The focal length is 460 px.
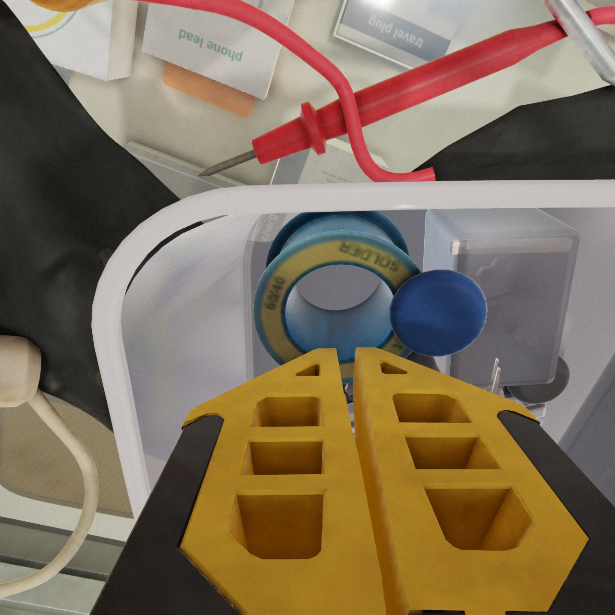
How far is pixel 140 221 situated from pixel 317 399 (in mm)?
71

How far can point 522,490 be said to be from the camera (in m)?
0.055

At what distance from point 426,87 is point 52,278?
0.110 metres

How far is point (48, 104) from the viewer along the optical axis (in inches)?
4.10

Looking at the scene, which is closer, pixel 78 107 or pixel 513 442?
pixel 513 442

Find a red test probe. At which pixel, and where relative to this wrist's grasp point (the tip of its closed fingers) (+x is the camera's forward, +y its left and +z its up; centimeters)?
(380,105), offset (0.3, -0.9, 5.8)

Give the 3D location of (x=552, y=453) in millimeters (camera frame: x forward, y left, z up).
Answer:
(62, -33, -20)

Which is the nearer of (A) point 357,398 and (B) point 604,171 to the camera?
(A) point 357,398

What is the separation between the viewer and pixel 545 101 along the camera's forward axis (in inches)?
4.31

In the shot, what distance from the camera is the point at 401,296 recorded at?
99 mm

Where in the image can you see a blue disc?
[423,321]

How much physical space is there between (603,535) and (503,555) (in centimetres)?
1.2

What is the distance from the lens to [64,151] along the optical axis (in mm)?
110

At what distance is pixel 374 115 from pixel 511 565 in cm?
9.3

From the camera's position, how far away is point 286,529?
6.2cm

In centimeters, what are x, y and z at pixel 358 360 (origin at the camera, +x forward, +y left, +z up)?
(9.3, -1.0, -1.1)

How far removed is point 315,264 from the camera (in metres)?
0.100

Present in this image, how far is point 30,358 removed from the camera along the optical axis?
13.3 cm

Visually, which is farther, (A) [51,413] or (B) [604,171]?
(A) [51,413]
